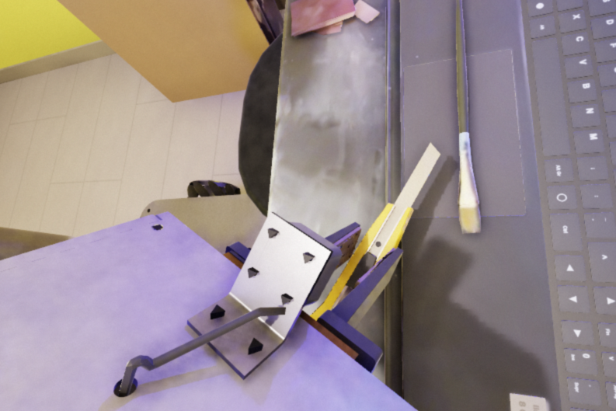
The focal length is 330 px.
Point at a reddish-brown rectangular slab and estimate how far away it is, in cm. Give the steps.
Location: (315, 15)
Edge pixels: (291, 16), (353, 3)
Size in the image = √((353 − 291)² + (16 − 3)²) = 63 px
Physical size ≈ 7.0 cm
Depth = focal length × physical size ÷ size in the image = 330 × 7.0 ÷ 63 = 36.7 cm
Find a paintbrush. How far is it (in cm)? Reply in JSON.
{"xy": [471, 200], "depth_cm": 22.3}
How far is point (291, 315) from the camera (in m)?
0.108
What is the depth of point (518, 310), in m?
0.205
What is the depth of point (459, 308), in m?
0.216
